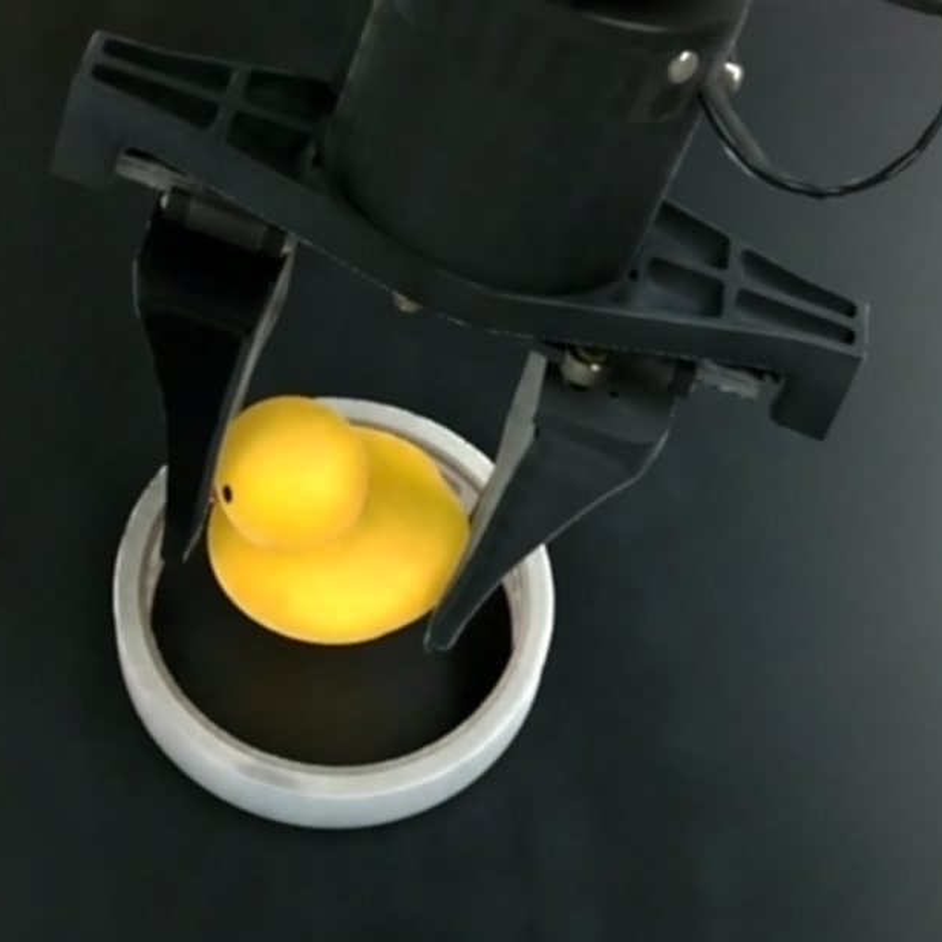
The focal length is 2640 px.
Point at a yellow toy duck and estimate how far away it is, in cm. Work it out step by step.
Location: (331, 539)
Edges: (281, 632), (373, 428)
Apparent size = sqrt((373 - 281)^2 + (632 - 428)^2) = 224 px
True size: about 4.5 cm
Depth = focal length * true size / apparent size = 2640 * 4.5 / 224 = 53.0 cm
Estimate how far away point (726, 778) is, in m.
0.545
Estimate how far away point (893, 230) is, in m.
0.598
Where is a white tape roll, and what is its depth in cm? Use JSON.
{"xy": [431, 783], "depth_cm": 52.4}
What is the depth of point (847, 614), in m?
0.561
